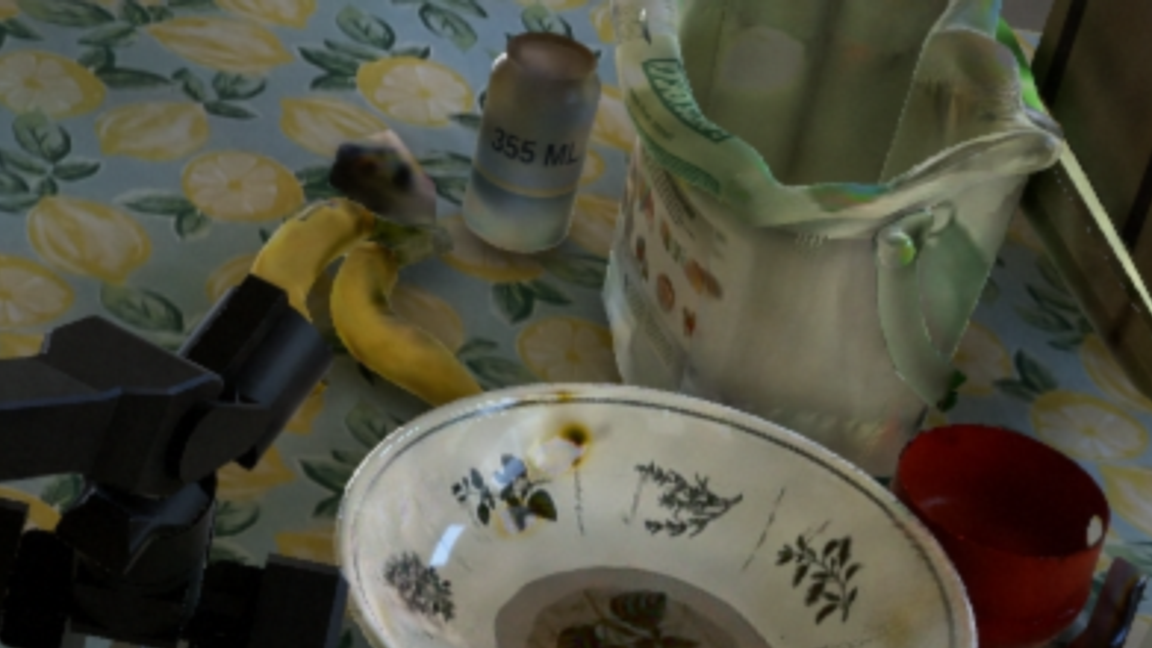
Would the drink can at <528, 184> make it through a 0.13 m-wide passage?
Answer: Yes.
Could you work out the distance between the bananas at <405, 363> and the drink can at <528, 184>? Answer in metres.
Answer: ~0.2 m.
